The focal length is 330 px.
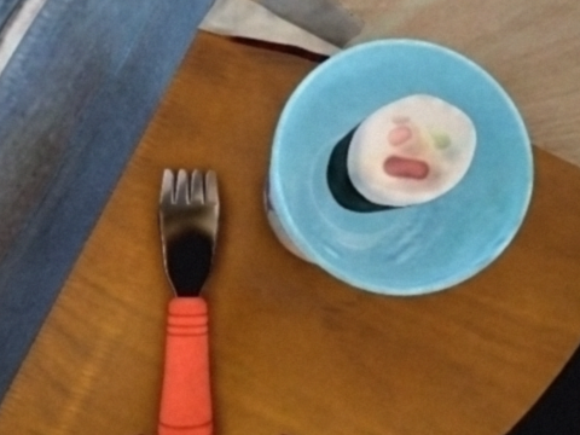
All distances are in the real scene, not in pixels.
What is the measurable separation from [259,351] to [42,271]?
0.587 ft

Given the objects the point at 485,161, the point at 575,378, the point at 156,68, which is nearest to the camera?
the point at 575,378

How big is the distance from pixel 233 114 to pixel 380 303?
4.46 inches

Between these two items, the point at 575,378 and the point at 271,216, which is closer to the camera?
the point at 575,378

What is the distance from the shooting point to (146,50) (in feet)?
0.695

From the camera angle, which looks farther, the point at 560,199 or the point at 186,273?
the point at 560,199

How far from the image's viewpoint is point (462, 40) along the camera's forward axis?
14.9 centimetres

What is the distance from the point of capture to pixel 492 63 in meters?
0.155

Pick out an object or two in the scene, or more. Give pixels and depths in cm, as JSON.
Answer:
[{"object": "sushi", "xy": [388, 173], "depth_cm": 9.9}]

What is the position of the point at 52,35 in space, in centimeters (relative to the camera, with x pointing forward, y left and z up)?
(12.9, 10.6, 8.1)

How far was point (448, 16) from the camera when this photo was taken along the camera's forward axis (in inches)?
5.53

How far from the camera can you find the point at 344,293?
163 mm

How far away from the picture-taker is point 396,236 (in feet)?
0.433

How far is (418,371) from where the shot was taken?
167 millimetres

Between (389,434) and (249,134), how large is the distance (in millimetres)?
153

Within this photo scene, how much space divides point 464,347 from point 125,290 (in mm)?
160

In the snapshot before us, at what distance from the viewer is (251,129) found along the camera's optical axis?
16.0 cm

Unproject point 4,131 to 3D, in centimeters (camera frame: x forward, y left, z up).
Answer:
(12.5, 12.8, 3.9)
